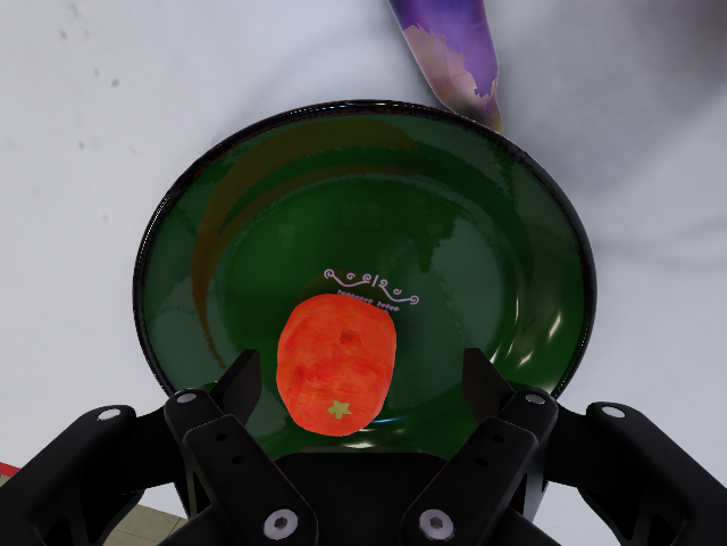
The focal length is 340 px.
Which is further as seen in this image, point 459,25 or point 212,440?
point 459,25

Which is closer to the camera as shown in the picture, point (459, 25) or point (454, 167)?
point (459, 25)

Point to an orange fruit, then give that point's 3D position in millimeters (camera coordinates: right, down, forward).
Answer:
(327, 345), at (-16, 33, 155)

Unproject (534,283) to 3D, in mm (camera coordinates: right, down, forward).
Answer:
(88, 6, 173)

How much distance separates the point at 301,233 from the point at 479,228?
0.090 m

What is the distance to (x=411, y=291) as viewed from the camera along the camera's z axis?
0.187 m

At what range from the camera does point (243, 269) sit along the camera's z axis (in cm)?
18.0

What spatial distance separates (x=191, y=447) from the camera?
0.073 metres

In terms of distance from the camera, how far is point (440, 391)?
221 mm

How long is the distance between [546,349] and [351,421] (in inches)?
4.39

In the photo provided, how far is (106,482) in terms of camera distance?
8.9 centimetres

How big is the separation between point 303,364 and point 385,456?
8.0 centimetres

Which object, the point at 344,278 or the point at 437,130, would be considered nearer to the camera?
the point at 437,130

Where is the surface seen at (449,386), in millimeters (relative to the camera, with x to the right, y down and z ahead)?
(56, 74, 219)

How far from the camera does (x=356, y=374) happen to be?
15.0 centimetres

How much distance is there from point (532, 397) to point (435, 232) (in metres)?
0.093

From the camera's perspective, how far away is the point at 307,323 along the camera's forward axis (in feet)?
0.539

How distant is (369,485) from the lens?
7.0 cm
